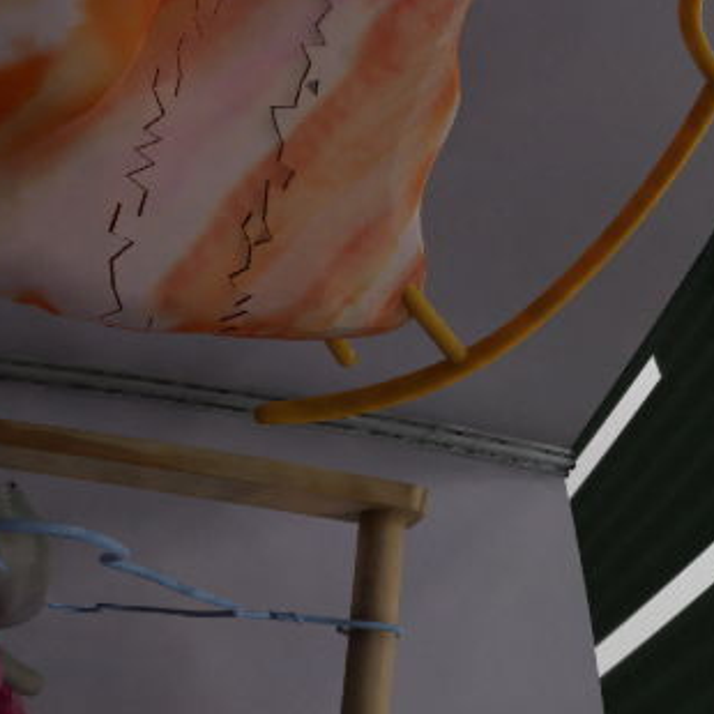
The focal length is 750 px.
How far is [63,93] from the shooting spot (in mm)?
128

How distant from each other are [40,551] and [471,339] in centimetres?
62.5

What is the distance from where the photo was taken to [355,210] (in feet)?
0.668

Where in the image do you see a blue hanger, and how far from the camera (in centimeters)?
(51, 530), 18.7 centimeters

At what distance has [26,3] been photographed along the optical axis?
11.1cm

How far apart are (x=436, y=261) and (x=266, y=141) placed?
651 millimetres

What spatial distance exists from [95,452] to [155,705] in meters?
0.367

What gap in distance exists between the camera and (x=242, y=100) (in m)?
0.176

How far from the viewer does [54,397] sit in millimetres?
895

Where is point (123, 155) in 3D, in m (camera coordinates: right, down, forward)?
(-0.054, -0.050, 0.169)

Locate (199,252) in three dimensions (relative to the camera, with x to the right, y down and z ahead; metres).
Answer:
(-0.039, -0.028, 0.188)

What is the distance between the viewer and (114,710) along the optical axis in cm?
62.3

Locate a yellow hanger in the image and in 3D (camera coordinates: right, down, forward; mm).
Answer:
(424, 381), at (23, 8, 254)

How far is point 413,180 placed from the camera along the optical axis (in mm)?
213

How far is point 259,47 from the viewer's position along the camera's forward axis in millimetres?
174

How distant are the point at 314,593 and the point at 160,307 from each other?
0.645m
